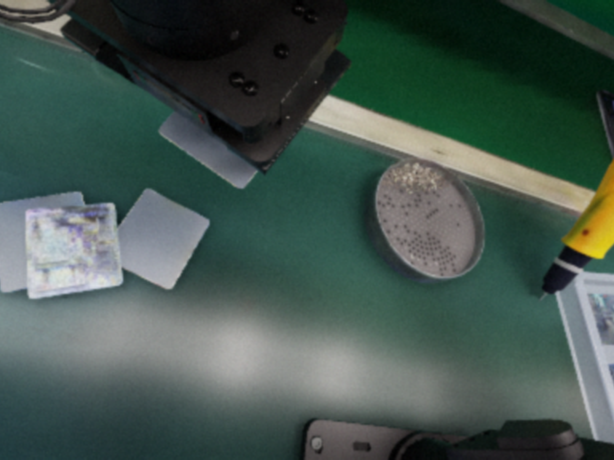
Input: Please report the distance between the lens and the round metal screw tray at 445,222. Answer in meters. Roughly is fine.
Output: 0.39 m
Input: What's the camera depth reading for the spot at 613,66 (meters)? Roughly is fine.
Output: 0.69 m
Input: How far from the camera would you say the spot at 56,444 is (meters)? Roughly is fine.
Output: 0.23 m
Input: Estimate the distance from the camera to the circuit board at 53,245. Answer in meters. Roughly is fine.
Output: 0.26 m
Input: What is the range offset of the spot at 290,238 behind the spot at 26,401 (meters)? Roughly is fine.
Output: 0.10 m
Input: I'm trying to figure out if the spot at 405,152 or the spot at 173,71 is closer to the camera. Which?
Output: the spot at 173,71
